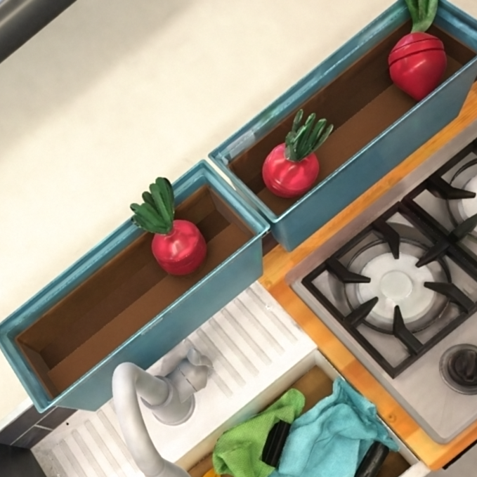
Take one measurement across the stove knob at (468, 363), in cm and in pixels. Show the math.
Real size: about 3.7 cm
Edges: (468, 349), (468, 387)
Apparent size = 387 - 349 = 38 px
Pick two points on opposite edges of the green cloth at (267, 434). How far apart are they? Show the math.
Real size: about 11.7 cm
Edges: (224, 474), (304, 401)
Apparent size = sqrt((304 - 224)^2 + (474 - 401)^2) = 108 px
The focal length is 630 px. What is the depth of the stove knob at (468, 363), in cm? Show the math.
Depth = focal length * real size / apparent size = 630 * 3.7 / 38 = 61.3 cm
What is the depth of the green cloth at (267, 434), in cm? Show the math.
Depth = focal length * real size / apparent size = 630 * 11.7 / 108 = 68.2 cm
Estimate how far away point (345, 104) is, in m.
0.650
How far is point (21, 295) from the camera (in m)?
1.462
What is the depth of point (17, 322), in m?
0.608
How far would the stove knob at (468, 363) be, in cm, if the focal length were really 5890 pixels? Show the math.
Depth = focal length * real size / apparent size = 5890 * 3.7 / 38 = 573.5 cm
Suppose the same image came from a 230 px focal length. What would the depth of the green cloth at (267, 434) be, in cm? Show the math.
Depth = focal length * real size / apparent size = 230 * 11.7 / 108 = 24.9 cm
